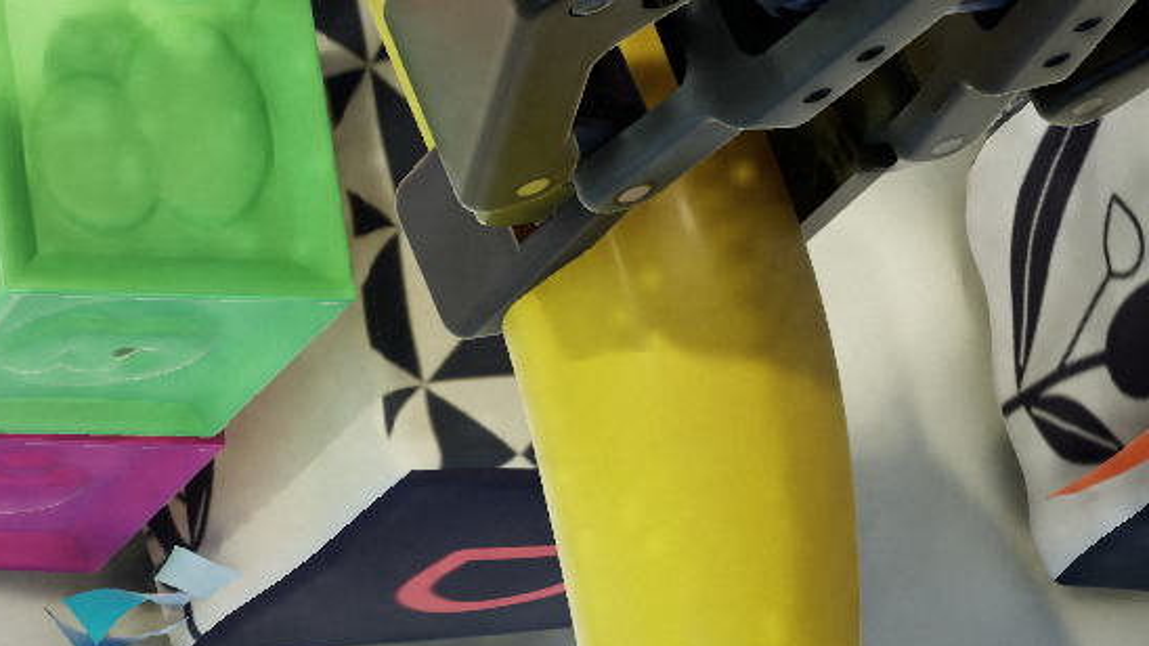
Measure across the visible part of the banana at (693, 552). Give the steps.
Actual span ≈ 3.7 cm
Edge pixels: (564, 583), (857, 515)
Span in the image = √((857 − 564)² + (583 − 515)²) = 301 px
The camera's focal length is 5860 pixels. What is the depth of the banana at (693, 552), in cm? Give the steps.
Distance from the camera = focal length × actual span ÷ span in the image = 5860 × 3.7 ÷ 301 = 72.0 cm
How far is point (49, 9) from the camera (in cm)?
82.3
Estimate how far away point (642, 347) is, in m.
0.695
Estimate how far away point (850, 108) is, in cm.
70.8
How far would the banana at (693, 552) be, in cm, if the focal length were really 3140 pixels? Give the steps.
Distance from the camera = focal length × actual span ÷ span in the image = 3140 × 3.7 ÷ 301 = 38.6 cm
